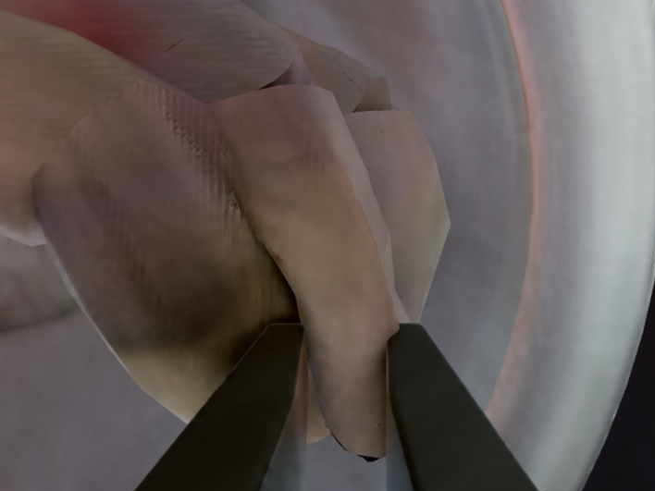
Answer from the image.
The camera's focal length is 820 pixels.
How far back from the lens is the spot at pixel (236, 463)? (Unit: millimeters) About 70 mm.
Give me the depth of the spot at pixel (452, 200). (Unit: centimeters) About 18.3 cm.
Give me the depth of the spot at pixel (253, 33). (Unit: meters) About 0.098 m.
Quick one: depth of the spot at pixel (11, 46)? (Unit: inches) About 3.4 in.
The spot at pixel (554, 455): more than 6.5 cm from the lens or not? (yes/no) Yes.
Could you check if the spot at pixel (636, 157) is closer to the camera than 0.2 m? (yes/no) Yes.
